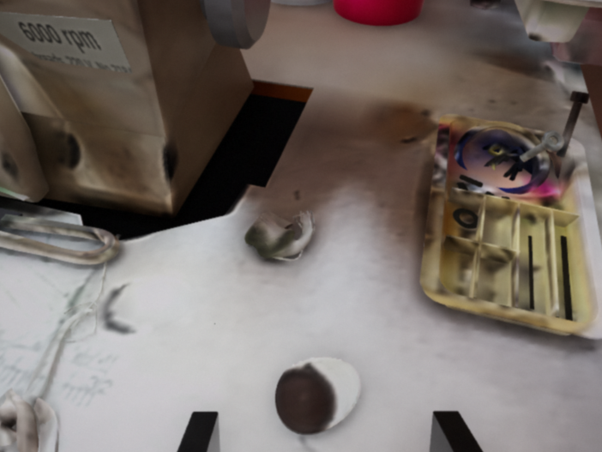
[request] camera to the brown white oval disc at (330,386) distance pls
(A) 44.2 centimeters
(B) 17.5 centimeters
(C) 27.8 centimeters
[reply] B
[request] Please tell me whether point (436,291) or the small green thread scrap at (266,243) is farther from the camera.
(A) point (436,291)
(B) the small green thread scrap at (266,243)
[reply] B
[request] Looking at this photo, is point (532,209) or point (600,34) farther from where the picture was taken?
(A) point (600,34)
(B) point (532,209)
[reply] A
